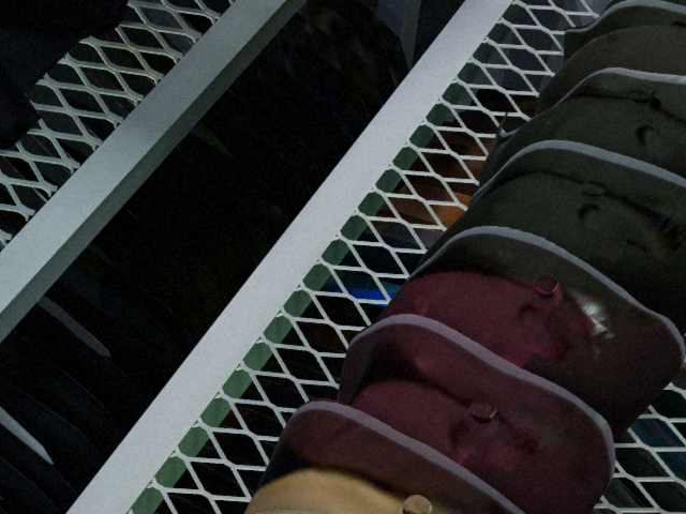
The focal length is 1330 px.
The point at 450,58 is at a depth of 1051 millimetres.
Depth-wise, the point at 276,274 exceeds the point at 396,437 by 179 millimetres.
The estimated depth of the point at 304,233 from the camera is 960 millimetres.
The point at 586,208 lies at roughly 851 millimetres from the camera.
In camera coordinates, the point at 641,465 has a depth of 1097 millimetres.
